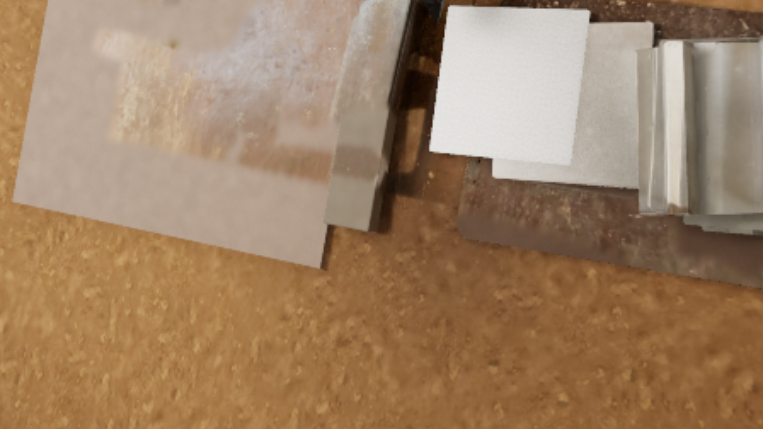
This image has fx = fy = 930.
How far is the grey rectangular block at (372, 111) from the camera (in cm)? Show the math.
Actual size ~ 12.4 cm
Edges: (342, 106), (396, 115)
Size in the image = sqrt((396 - 342)**2 + (115 - 106)**2) = 55 px
Distance = focal length * actual size / size in the image = 930 * 12.4 / 55 = 209.7 cm
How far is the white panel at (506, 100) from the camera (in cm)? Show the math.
Actual size ~ 31.3 cm
Edges: (500, 158), (518, 8)
Size in the image = sqrt((518 - 500)**2 + (158 - 8)**2) = 151 px
Distance = focal length * actual size / size in the image = 930 * 31.3 / 151 = 192.8 cm
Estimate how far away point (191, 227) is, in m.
2.238
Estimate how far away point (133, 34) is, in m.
2.362
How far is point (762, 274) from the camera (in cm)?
171.0
